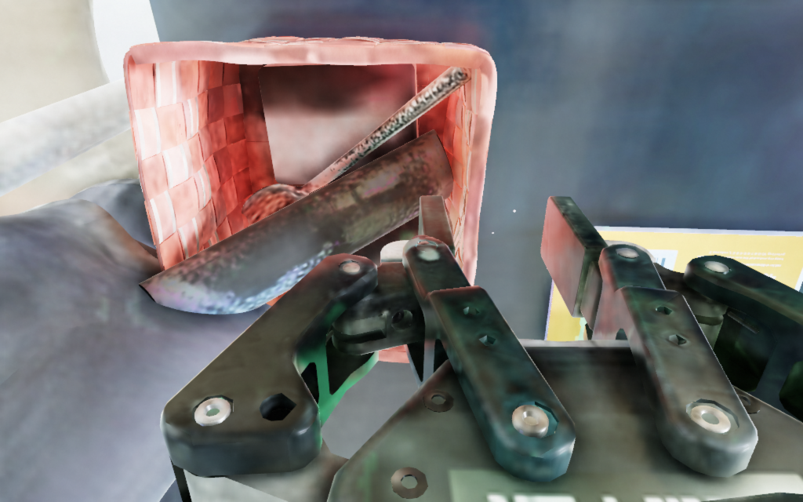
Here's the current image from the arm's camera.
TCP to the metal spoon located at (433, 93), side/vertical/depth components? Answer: Move 1.6 centimeters left, 2.8 centimeters up and 6.4 centimeters forward.
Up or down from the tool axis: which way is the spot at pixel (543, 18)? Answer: To aim directly at the spot at pixel (543, 18), the end effector must shift, in its own frame, up.
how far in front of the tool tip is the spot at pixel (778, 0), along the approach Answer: 10.1 centimeters along the approach axis.
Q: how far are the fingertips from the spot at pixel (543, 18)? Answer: My estimate: 12.8 centimeters.
